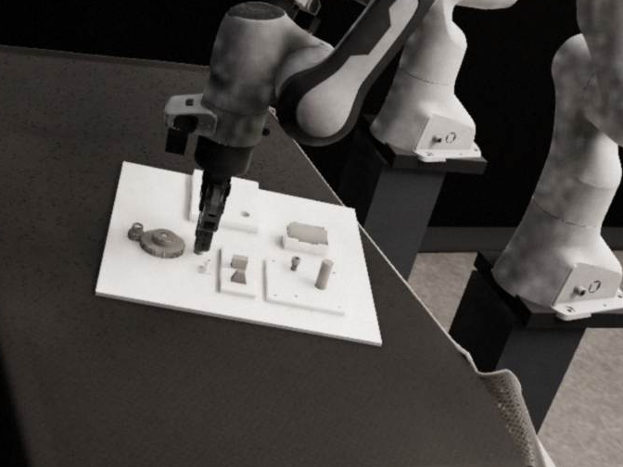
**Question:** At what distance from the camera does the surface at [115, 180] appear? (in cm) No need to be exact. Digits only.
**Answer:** 164

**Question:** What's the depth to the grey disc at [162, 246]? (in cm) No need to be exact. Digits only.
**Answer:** 147

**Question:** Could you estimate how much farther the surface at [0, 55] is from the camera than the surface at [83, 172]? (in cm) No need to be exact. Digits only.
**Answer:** 31

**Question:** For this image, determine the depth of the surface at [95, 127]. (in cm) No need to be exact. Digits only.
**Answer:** 178

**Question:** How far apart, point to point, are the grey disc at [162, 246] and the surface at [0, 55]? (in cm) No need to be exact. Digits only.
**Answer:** 68

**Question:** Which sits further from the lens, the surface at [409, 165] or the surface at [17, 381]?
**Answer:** surface at [409, 165]

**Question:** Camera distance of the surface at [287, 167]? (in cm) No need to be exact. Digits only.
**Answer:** 184

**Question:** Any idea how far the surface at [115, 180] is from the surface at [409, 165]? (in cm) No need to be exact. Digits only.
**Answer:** 59

